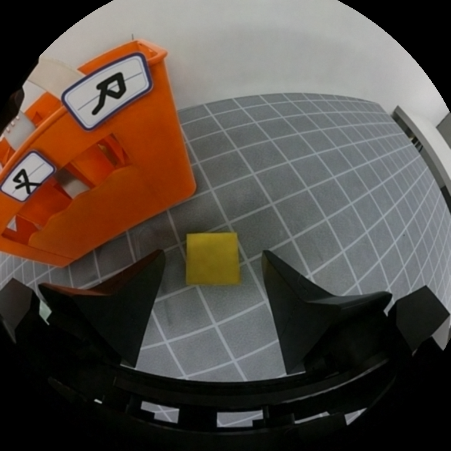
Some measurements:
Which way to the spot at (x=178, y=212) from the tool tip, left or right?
left

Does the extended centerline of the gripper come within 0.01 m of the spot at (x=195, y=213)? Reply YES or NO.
NO

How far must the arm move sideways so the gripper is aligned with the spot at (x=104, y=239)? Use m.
left 0.110 m

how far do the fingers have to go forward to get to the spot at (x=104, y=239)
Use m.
0.030 m

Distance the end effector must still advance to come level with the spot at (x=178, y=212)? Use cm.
5.9 cm

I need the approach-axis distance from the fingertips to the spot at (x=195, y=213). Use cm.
5.8 cm

